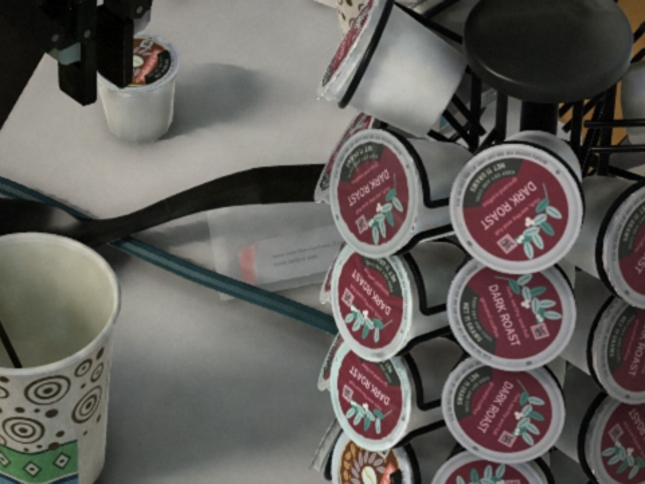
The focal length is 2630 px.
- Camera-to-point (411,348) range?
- Approx. 41.5 inches
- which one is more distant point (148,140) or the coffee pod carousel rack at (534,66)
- Point (148,140)
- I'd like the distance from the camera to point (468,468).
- Approx. 43.0 inches
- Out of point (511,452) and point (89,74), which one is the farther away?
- Point (89,74)
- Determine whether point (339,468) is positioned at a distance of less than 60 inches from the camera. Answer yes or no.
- Yes
